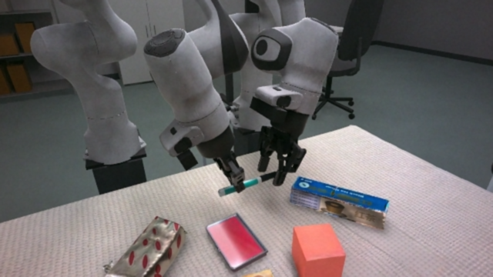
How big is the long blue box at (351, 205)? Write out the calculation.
Physical size: about 20.6 cm
Edge pixels: (291, 188), (386, 215)
Apparent size = sqrt((386 - 291)^2 + (215 - 188)^2) = 99 px
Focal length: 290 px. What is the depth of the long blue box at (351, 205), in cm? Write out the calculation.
Depth = focal length * physical size / apparent size = 290 * 20.6 / 99 = 60.3 cm
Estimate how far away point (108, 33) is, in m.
0.750
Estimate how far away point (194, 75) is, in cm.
44.9
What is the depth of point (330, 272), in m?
0.504
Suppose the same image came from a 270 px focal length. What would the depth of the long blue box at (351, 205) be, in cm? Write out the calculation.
Depth = focal length * physical size / apparent size = 270 * 20.6 / 99 = 56.2 cm
